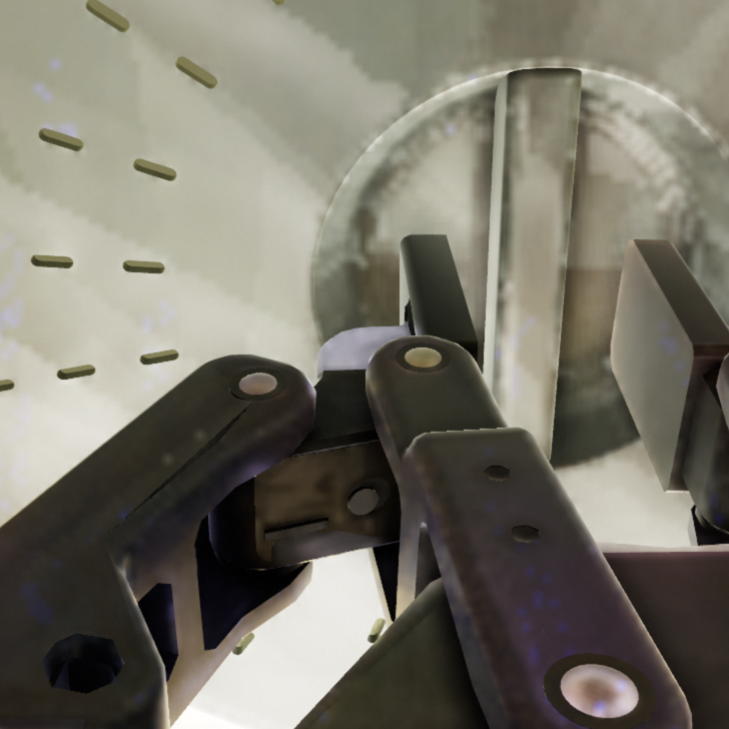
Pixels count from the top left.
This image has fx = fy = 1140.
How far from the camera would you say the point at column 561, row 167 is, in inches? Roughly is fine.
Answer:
about 6 inches
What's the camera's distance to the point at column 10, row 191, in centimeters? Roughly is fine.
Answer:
about 16 centimeters
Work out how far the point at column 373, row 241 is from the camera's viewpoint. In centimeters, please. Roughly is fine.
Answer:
about 18 centimeters
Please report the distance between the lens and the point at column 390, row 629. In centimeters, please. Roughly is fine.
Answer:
about 10 centimeters
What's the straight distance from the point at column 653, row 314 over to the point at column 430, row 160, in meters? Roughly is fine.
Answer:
about 0.04 meters
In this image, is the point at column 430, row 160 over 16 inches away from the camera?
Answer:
no
